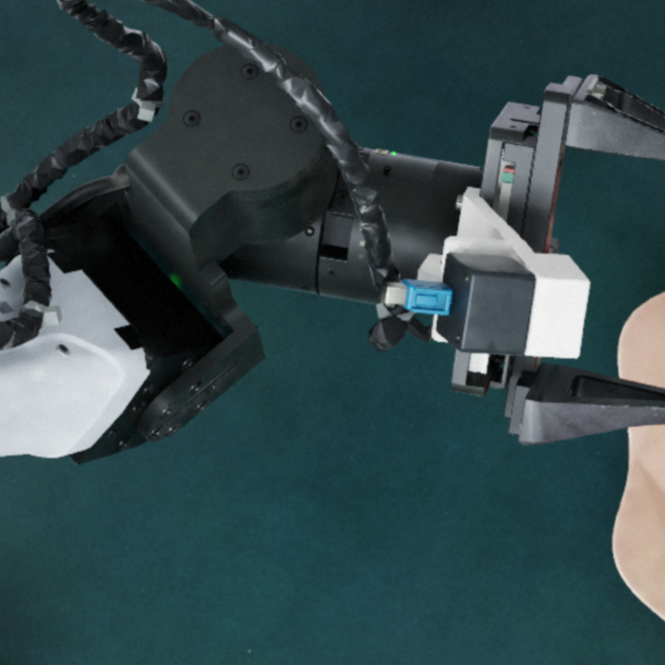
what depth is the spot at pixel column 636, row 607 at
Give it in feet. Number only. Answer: 5.9
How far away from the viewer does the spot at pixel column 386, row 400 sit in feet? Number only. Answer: 6.0
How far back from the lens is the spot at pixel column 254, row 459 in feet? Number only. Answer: 6.0
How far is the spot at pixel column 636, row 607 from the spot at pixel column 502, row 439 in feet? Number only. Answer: 0.3
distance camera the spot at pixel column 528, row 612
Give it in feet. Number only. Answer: 5.9
